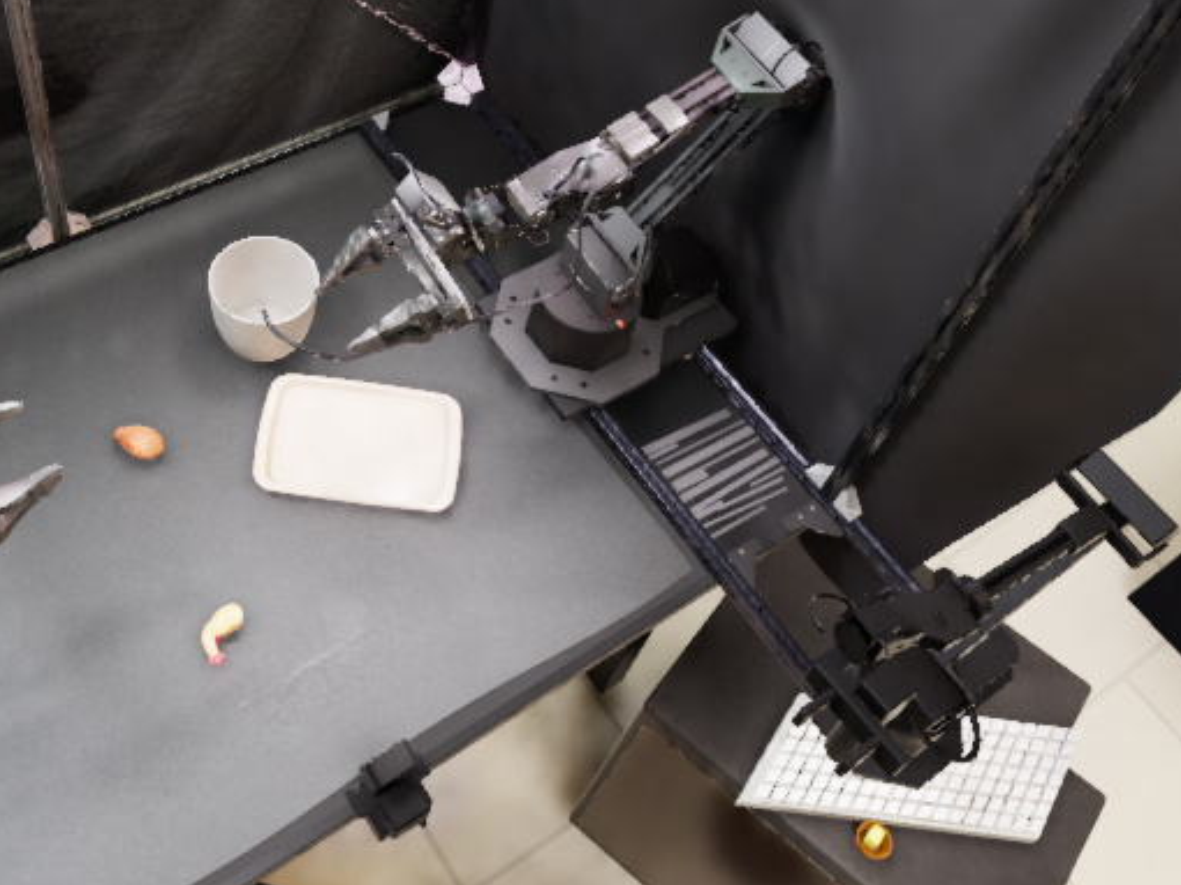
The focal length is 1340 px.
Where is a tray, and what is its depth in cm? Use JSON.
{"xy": [334, 425], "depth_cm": 152.3}
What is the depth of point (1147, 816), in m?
2.14
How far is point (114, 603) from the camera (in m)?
1.37
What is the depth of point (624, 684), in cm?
217.1
